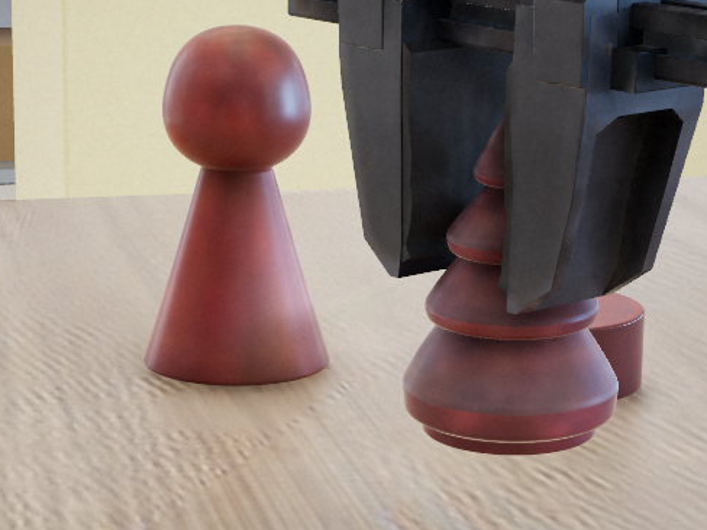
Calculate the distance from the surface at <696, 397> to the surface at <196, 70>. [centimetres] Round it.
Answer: ~12 cm
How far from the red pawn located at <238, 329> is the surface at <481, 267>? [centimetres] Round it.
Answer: ~12 cm
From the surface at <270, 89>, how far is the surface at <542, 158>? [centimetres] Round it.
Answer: ~14 cm
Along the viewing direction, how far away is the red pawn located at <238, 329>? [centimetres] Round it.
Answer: ~48 cm
